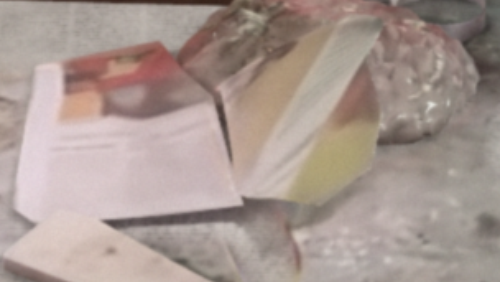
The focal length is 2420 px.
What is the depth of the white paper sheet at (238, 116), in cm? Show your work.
True size ≈ 27.3 cm
Edges: (24, 131), (381, 107)
Apparent size = √((381 - 24)² + (131 - 107)²) = 358 px
Depth = focal length · true size / apparent size = 2420 · 27.3 / 358 = 184.5 cm
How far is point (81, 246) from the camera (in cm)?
167.3
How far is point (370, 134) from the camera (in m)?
1.716
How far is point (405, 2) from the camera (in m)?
1.986
